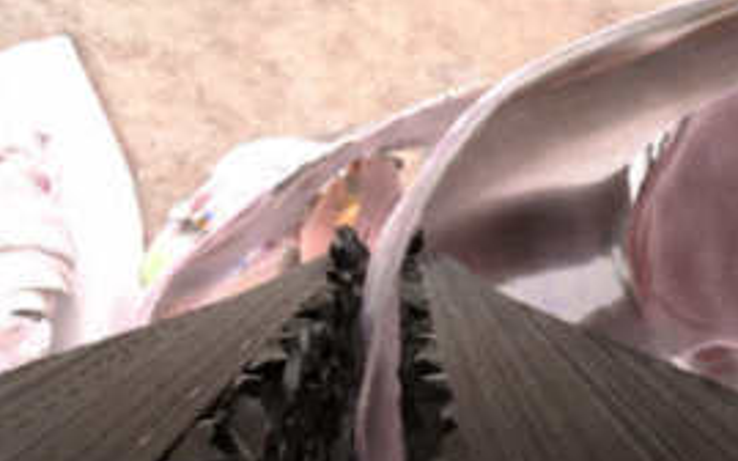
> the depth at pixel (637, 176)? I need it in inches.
31.0 inches.
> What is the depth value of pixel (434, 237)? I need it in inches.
4.3 inches.
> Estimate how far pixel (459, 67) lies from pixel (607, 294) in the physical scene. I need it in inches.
29.7 inches.
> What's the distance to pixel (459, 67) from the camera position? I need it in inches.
33.2 inches.
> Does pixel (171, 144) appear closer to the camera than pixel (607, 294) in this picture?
No.
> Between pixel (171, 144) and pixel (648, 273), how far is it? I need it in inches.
27.0 inches.
